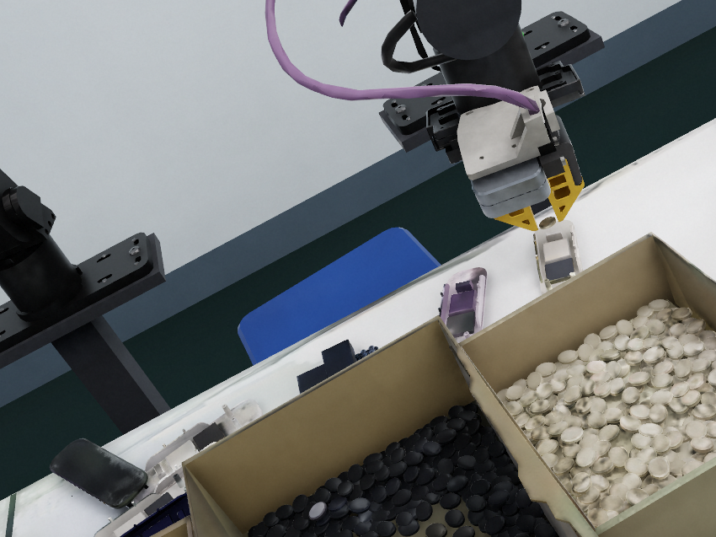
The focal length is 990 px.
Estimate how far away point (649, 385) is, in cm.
55.6
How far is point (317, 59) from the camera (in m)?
2.266
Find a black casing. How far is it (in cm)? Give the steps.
Position in the image: (81, 453)
Endpoints: (88, 493), (112, 453)
Size in the image = sqrt((112 - 88)^2 + (493 - 453)^2) = 47 px
Real size: about 3.2 cm
Distance from the camera = focal length * real size / size in the image = 990 * 3.2 / 47 = 67.4 cm
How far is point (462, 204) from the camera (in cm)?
230.5
